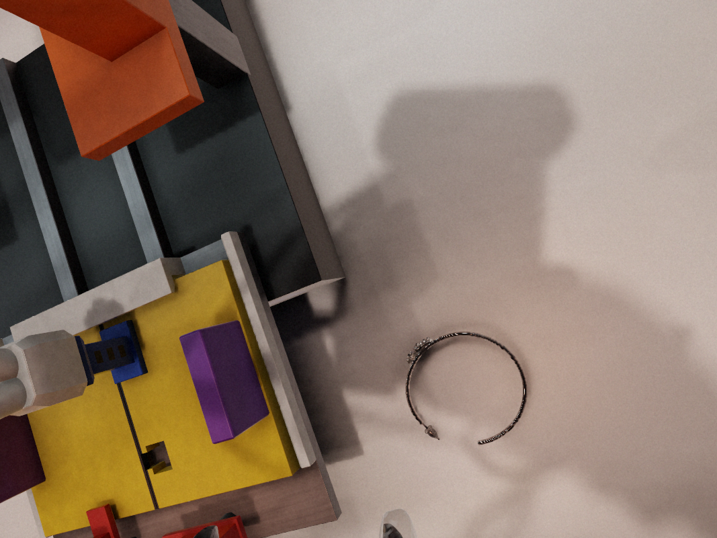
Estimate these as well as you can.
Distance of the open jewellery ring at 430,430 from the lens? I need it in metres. 0.226 metres.
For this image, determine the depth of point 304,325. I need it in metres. 0.248 metres.
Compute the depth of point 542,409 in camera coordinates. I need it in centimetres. 21.5 centimetres.
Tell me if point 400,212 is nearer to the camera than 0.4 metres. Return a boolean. True
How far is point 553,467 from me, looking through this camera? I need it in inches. 8.4 inches.
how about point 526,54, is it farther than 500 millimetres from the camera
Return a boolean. False
